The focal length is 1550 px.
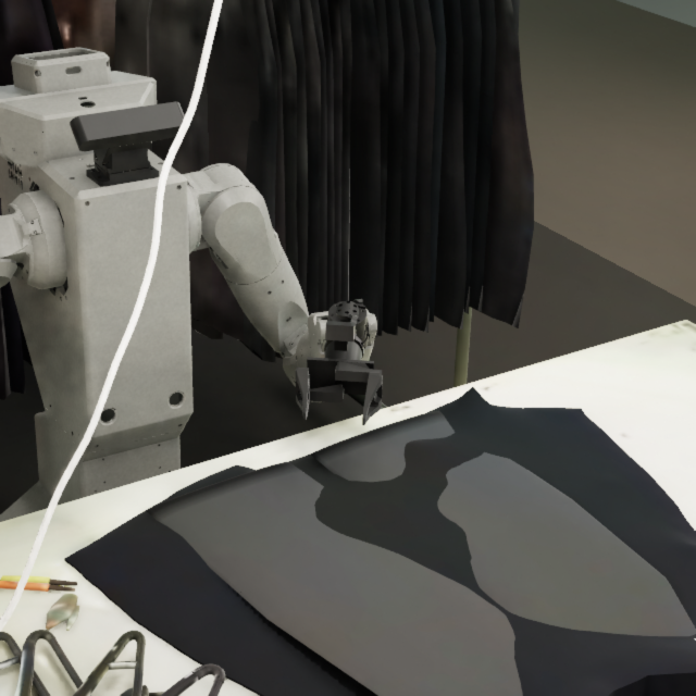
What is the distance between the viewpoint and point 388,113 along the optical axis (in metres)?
3.07

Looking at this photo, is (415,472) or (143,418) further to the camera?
(143,418)

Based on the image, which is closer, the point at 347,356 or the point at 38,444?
the point at 347,356

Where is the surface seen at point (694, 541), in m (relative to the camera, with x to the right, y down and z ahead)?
(0.495, 0.276, 2.219)

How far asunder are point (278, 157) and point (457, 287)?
1.734 ft

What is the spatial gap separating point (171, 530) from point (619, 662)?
70.1cm

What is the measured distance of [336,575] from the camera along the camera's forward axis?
6.931 feet

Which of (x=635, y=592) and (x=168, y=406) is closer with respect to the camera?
(x=635, y=592)

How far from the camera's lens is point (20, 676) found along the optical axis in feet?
6.38

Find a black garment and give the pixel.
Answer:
(348, 624)

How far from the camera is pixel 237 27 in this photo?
291.9 cm

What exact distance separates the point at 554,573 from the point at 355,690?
0.33m

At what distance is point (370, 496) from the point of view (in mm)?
2303

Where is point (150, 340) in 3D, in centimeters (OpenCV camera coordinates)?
(-31.6, -1.1, 248.3)

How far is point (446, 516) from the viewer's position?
2242 mm

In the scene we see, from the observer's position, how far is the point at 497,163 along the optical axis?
10.683 feet

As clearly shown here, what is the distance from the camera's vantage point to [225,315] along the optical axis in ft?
10.59

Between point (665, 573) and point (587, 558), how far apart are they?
10.7cm

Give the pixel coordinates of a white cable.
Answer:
[199,88]
